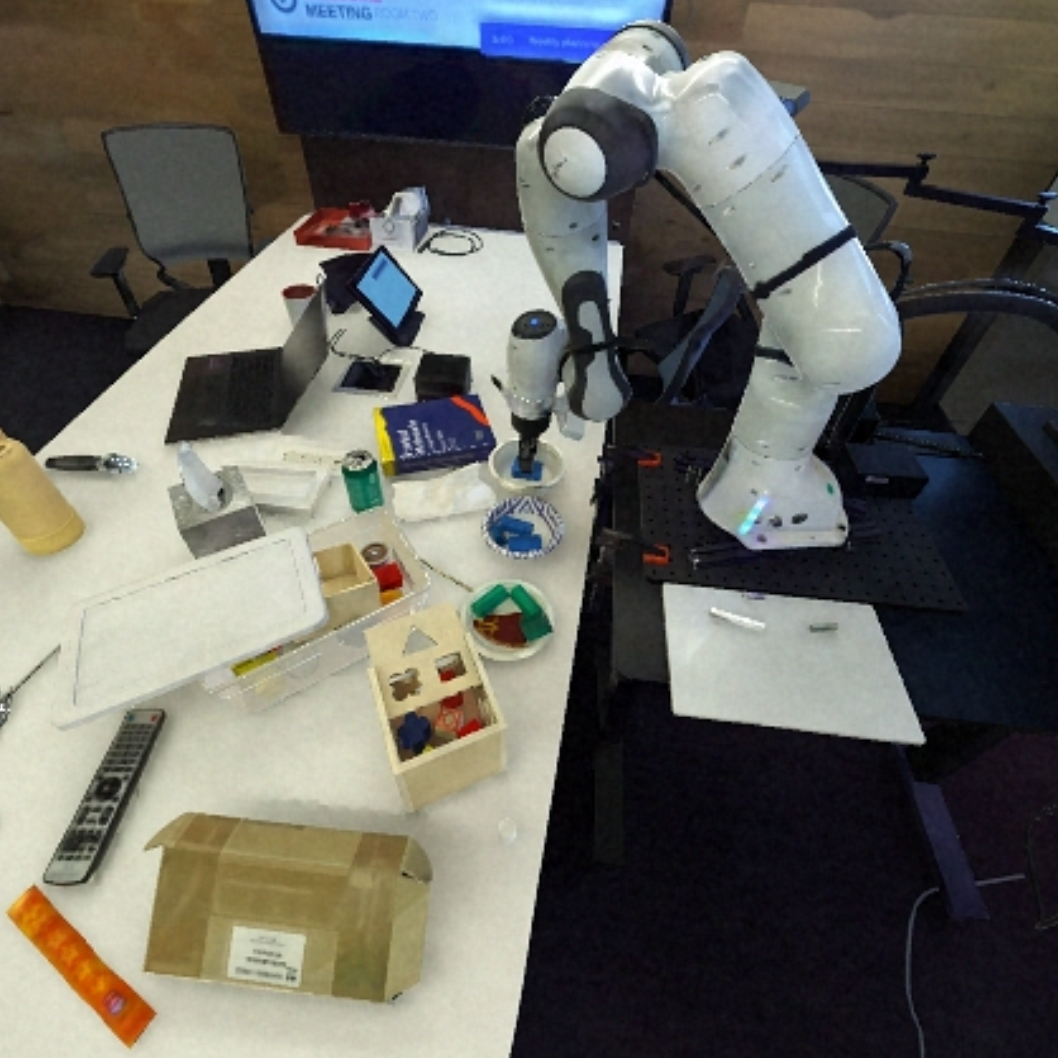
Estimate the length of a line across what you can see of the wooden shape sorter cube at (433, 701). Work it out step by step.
Actual size ≈ 23.7 cm
Endpoints: (405, 615), (463, 789)
Size in pixels = √((463 − 405)² + (789 − 615)²) = 183 px
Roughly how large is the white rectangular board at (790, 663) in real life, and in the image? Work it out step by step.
Actual size ≈ 29.6 cm
Endpoints: (668, 650), (897, 675)
Size in pixels = √((897 − 668)² + (675 − 650)²) = 230 px
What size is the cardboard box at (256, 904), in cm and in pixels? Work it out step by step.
Actual size ≈ 28.1 cm
Endpoints: (154, 893), (424, 924)
Size in pixels = √((424 − 154)² + (924 − 893)²) = 272 px
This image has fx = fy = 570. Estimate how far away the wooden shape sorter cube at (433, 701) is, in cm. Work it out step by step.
Depth = focal length × actual size / size in pixels = 570 × 23.7 / 183 = 73.8 cm
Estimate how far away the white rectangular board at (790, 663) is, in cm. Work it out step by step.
Depth = focal length × actual size / size in pixels = 570 × 29.6 / 230 = 73.4 cm
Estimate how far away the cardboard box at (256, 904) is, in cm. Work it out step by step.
Depth = focal length × actual size / size in pixels = 570 × 28.1 / 272 = 58.9 cm
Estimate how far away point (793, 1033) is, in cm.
114.1
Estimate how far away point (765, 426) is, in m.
0.735
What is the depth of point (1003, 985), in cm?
120.9
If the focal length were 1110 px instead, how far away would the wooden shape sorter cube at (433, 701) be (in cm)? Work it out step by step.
Depth = focal length × actual size / size in pixels = 1110 × 23.7 / 183 = 143.8 cm
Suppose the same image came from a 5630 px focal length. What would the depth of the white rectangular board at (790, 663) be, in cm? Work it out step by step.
Depth = focal length × actual size / size in pixels = 5630 × 29.6 / 230 = 724.6 cm
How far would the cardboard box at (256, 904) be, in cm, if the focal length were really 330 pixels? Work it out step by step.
Depth = focal length × actual size / size in pixels = 330 × 28.1 / 272 = 34.1 cm
